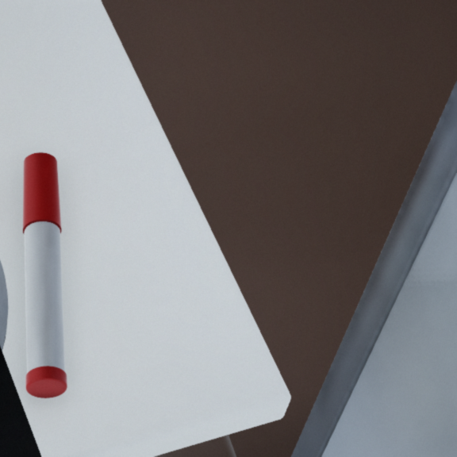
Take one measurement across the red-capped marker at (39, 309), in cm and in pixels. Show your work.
Actual size ≈ 1.7 cm
Edge pixels: (25, 309), (62, 309)
Apparent size = 62 - 25 = 37 px
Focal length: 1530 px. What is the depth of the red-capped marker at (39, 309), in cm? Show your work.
Depth = focal length × actual size / apparent size = 1530 × 1.7 / 37 = 70.3 cm
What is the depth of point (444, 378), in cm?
99.3
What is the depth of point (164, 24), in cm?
176.4
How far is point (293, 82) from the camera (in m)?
1.74
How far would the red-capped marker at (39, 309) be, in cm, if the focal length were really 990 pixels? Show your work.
Depth = focal length × actual size / apparent size = 990 × 1.7 / 37 = 45.5 cm
